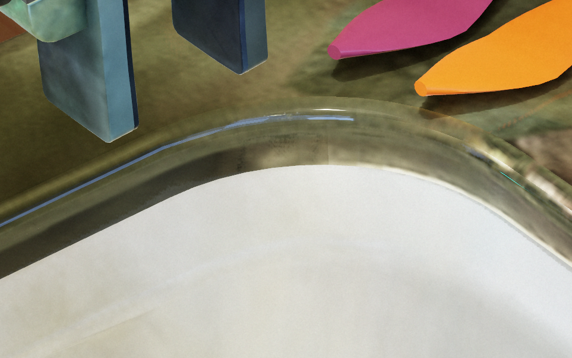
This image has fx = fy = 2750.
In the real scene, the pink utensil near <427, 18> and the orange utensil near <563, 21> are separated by 0.04 meters, point to point.
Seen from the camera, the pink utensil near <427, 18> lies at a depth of 0.90 meters.
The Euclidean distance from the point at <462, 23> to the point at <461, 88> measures 0.04 meters.
